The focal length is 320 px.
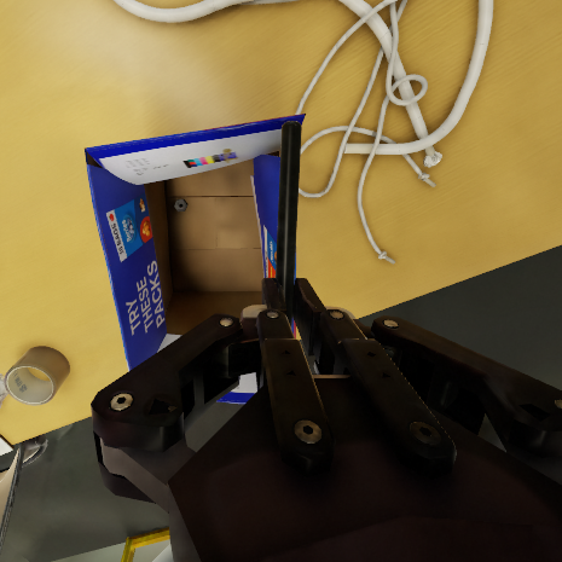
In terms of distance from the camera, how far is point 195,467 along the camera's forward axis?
7.1 cm

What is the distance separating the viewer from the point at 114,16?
12.97 inches

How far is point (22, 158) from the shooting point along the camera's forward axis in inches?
15.02

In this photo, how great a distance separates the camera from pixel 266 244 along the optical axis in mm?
308

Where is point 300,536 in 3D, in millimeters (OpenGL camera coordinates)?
(2, -43, -62)

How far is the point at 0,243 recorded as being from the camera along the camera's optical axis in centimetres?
43.0

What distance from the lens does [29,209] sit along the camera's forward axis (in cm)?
41.4

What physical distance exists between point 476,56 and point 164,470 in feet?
1.742

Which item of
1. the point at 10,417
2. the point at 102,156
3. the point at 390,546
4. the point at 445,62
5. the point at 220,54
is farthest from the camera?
the point at 10,417

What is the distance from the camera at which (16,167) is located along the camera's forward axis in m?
0.385

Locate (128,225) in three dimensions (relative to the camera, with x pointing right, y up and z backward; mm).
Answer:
(-141, 53, -262)

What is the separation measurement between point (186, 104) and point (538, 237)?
0.552 metres

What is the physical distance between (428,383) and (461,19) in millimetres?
472

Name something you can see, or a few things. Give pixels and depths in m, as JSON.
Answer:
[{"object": "thin black rod", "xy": [294, 143], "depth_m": 0.155}]

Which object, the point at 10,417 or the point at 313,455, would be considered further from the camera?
the point at 10,417

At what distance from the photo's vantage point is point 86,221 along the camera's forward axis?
0.436 metres

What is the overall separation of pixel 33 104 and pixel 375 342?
51.0 cm

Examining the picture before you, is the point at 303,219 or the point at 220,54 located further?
the point at 303,219
